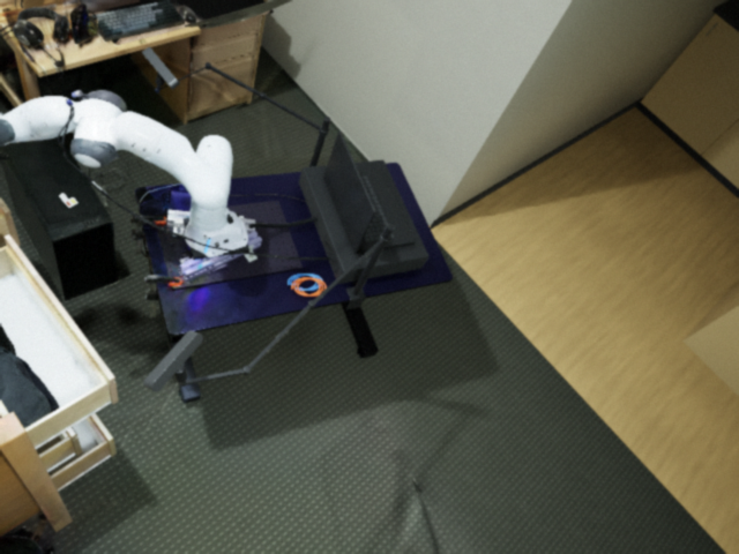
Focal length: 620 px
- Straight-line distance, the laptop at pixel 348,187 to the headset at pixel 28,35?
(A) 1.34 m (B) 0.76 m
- (A)
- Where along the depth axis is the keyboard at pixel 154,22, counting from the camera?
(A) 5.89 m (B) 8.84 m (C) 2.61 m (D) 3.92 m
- (C)
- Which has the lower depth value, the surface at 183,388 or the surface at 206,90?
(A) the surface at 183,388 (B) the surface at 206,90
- (A)
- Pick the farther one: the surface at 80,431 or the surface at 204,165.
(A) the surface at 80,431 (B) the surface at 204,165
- (A)
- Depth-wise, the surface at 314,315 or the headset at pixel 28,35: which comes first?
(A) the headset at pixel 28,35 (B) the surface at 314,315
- (A)
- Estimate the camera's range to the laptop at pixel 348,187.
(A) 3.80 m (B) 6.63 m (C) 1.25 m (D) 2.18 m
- (D)
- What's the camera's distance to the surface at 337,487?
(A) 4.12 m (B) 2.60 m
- (B)
